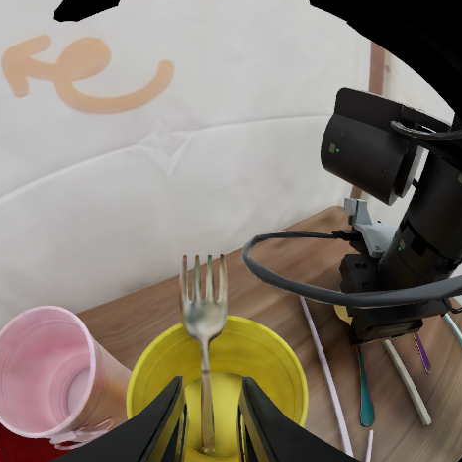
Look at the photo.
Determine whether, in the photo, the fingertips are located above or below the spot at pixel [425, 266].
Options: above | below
below
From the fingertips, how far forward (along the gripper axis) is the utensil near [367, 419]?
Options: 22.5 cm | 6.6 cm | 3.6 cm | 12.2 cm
3.6 cm
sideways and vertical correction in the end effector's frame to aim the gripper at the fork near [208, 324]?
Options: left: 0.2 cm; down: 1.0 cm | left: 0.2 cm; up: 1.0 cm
left: 0.2 cm; up: 1.0 cm
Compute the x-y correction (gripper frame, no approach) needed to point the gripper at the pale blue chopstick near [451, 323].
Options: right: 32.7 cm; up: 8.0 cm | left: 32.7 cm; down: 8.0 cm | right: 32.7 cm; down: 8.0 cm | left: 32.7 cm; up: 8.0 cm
right: 32.7 cm; down: 8.0 cm
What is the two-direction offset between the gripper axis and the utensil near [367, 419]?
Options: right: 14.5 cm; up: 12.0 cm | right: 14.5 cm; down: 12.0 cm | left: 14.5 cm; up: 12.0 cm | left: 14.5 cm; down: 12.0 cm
right: 14.5 cm; down: 12.0 cm
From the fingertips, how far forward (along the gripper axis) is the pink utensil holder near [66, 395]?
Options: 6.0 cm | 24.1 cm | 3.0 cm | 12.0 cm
6.0 cm
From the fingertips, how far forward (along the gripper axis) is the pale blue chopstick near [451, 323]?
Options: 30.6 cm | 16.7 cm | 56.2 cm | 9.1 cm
9.1 cm
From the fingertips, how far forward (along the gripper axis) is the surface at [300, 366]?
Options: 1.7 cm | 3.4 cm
1.7 cm
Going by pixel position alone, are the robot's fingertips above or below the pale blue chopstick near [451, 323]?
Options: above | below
below
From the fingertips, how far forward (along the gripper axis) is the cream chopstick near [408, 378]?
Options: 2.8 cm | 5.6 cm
5.6 cm
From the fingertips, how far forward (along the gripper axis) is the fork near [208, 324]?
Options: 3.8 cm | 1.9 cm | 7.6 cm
3.8 cm
